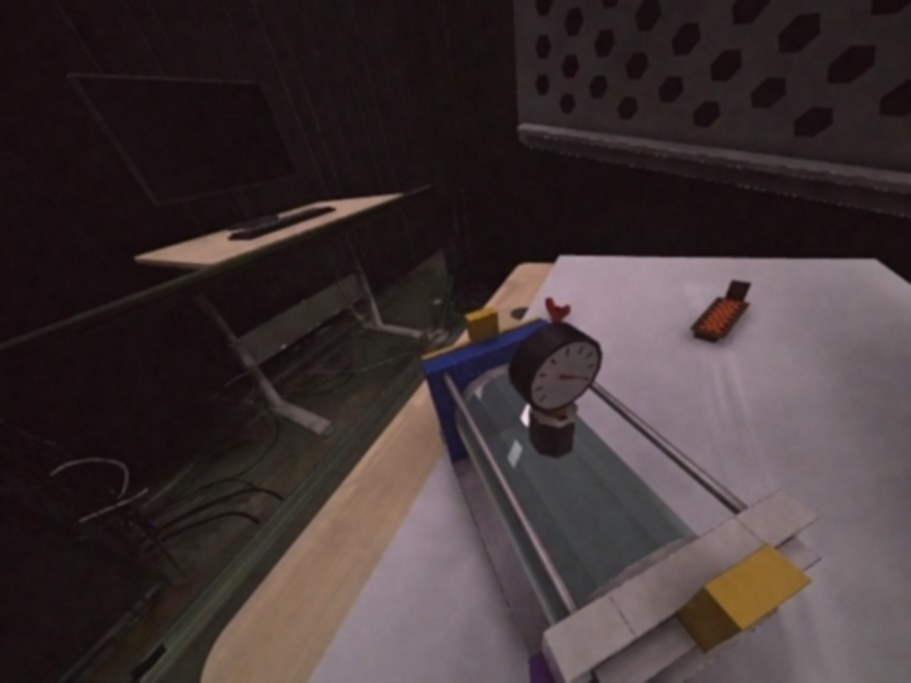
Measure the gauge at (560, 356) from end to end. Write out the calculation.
True span ≈ 4.2 cm
Edge pixels: (525, 401), (582, 331)
Apparent span = √((582 - 525)² + (401 - 331)²) = 90 px
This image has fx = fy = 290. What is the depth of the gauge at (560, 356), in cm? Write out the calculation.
Distance = focal length · true span / apparent span = 290 · 4.2 / 90 = 13.5 cm
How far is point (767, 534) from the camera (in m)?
0.106
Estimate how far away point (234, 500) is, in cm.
102.7
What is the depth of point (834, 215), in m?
1.088
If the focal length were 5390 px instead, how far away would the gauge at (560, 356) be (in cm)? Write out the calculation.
Distance = focal length · true span / apparent span = 5390 · 4.2 / 90 = 251.5 cm
